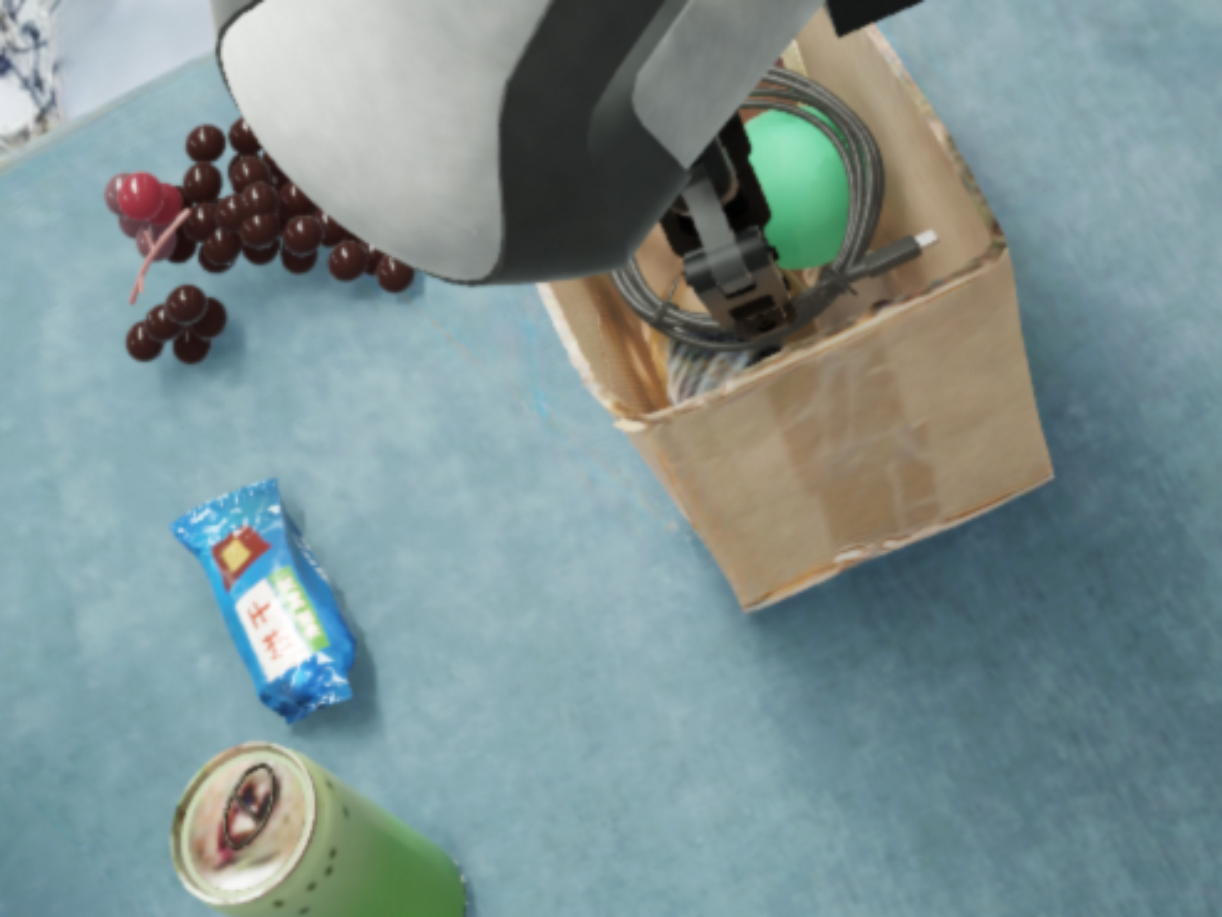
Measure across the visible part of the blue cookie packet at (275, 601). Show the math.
Actual size ≈ 4.7 cm
Endpoints: (225, 627), (326, 575)
Size in pixels = √((326 − 225)² + (627 − 575)²) = 114 px
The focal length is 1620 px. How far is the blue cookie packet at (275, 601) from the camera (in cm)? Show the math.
Distance = focal length × actual size / size in pixels = 1620 × 4.7 / 114 = 66.8 cm
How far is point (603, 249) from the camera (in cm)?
29.0
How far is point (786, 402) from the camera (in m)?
0.518
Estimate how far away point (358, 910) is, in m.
0.539
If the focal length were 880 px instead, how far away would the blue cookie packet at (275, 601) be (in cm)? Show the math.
Distance = focal length × actual size / size in pixels = 880 × 4.7 / 114 = 36.3 cm
